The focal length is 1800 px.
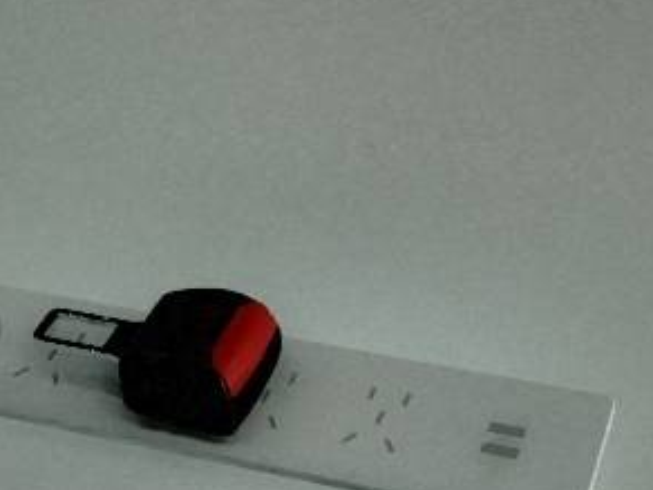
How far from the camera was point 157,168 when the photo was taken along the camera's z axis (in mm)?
779

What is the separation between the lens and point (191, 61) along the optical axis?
0.86 m

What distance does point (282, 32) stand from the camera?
878mm

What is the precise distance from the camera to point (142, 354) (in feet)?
2.05

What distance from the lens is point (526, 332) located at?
680 millimetres

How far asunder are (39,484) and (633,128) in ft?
1.05

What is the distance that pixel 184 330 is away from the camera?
63.1 cm

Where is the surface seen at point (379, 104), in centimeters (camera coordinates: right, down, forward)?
(2.4, -6.4, 81.9)

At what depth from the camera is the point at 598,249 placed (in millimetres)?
722

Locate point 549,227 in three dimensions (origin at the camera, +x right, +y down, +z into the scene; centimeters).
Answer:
(8.8, -0.7, 73.5)

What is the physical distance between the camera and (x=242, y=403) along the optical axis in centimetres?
64.0

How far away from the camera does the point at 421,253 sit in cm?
72.2

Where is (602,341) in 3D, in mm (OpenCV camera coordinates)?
(100, 35, 675)
